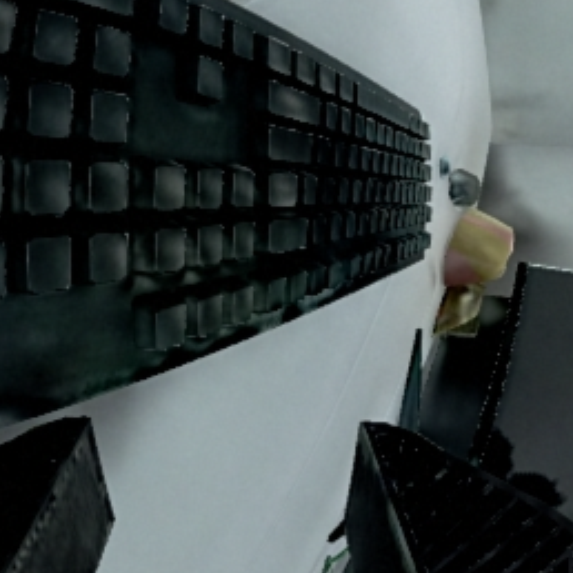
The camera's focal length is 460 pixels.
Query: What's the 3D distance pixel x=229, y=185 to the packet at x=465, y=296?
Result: roughly 577 millimetres
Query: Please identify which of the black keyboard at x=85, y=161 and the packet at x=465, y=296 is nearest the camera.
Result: the black keyboard
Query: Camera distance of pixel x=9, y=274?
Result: roughly 101 millimetres
